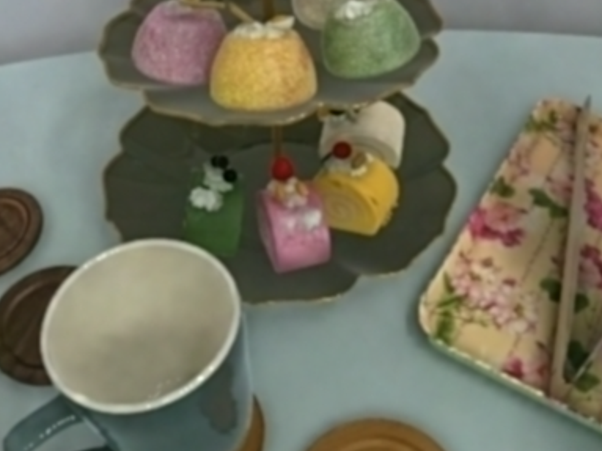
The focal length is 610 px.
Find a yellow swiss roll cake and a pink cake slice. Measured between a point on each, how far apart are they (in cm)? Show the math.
Yellow swiss roll cake: pixel (346, 198), depth ≈ 39.1 cm
Pink cake slice: pixel (277, 206), depth ≈ 36.6 cm
Gap across the image ≈ 4.4 cm
Depth gap = 39.1 - 36.6 = 2.5 cm
Total distance = √(gap across the image² + depth gap²) = √(4.4² + 2.5²) = 5.1 cm
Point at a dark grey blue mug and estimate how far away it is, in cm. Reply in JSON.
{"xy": [164, 318], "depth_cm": 29.9}
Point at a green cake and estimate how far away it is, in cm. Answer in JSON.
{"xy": [356, 51], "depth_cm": 30.9}
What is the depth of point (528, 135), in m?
0.484
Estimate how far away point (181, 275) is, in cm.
27.5
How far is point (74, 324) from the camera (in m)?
0.258
